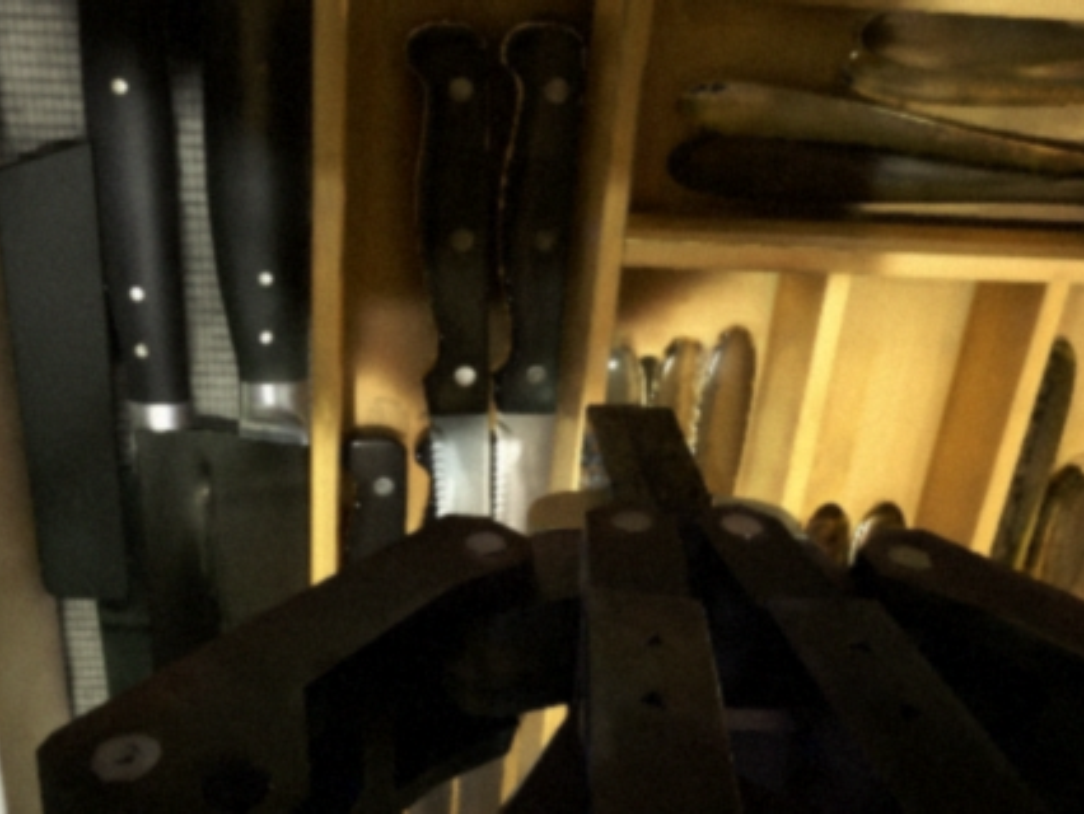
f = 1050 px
1. With the gripper opened to 2.1 inches, will the blade guard fit between the fingers?
Yes
2. Give the depth of the utensil near (782, 169) relative to the camera. Report lengths in inches. Roughly is fine. Spell it out.
Eleven inches
3. Please estimate how far the blade guard near (95, 550) lies from the utensil near (782, 169). Report lengths in inches. Roughly is fine. Spell it out.
Nine inches
